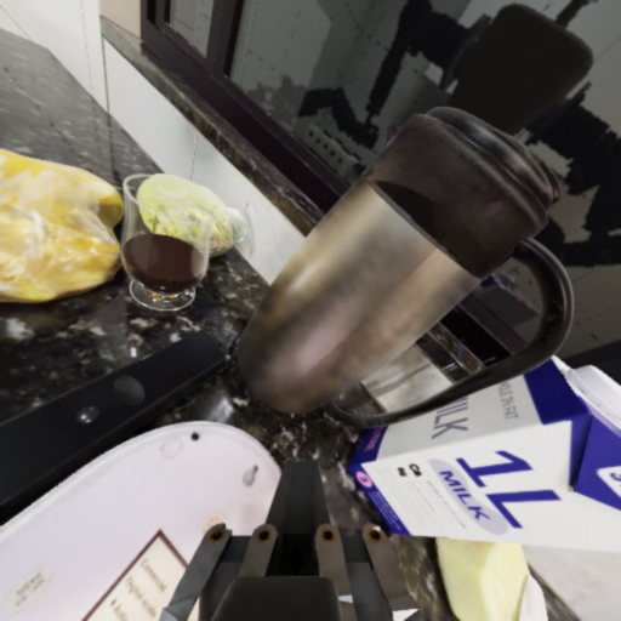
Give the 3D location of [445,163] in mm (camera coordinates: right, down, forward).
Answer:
(59, -65, 88)

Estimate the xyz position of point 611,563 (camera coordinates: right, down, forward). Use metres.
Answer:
(0.321, 0.269, 0.214)

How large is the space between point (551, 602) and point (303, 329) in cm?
47.8

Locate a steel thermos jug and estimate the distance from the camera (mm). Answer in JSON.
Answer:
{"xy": [381, 250], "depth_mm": 108}

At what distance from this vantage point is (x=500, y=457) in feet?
0.430

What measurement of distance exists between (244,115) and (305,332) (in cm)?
37.4

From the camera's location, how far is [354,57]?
0.773ft

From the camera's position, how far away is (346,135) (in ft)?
0.879

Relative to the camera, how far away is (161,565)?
0.105 m

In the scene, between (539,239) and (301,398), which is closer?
(301,398)

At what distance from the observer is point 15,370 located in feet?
0.463

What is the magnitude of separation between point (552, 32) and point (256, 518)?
436mm

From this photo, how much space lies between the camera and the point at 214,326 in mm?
241

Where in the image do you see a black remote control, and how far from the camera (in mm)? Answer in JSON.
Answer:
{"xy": [72, 417], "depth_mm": 128}

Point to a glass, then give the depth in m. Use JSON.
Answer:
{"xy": [153, 205], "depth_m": 0.187}

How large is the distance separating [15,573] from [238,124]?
474 millimetres

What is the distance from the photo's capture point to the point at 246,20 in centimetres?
28.2

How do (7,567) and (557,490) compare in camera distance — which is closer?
(7,567)

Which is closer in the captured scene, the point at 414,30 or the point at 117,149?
the point at 414,30

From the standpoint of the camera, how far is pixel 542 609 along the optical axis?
0.177m
